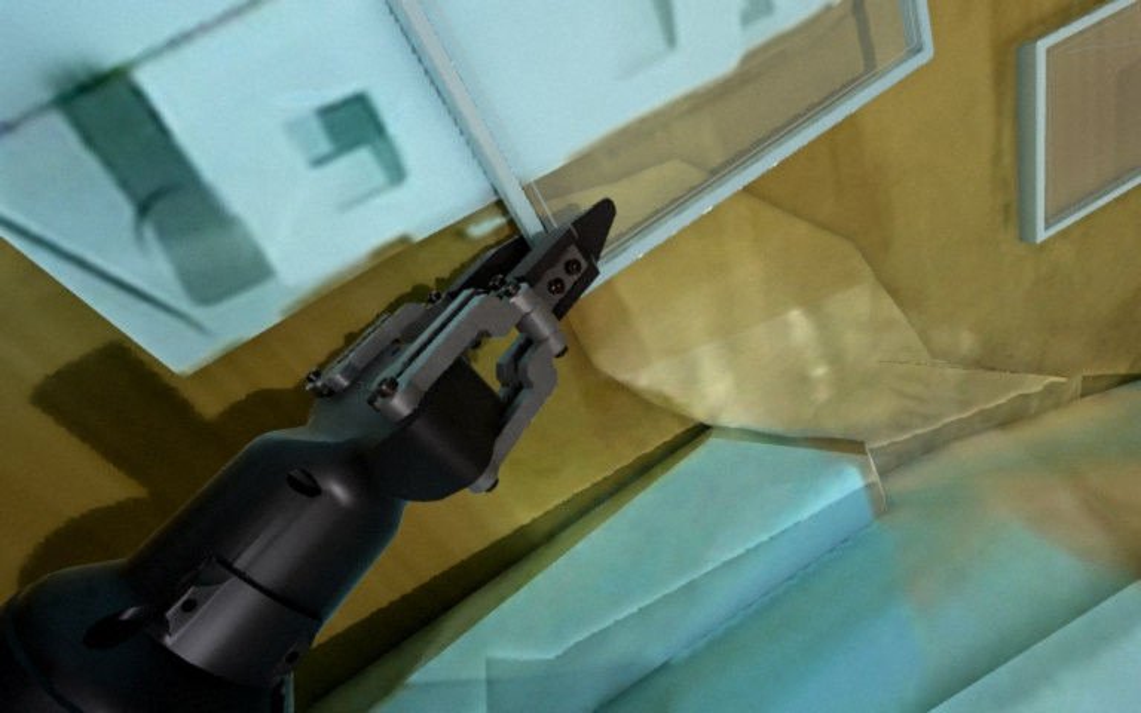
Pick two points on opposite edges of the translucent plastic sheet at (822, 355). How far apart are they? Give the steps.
Actual size ≈ 12.5 cm
Edge pixels: (785, 436), (866, 264)
Size in pixels = √((866 - 785)² + (436 - 264)²) = 190 px
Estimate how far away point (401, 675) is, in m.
0.238
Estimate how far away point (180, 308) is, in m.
0.188
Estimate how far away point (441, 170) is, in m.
0.201
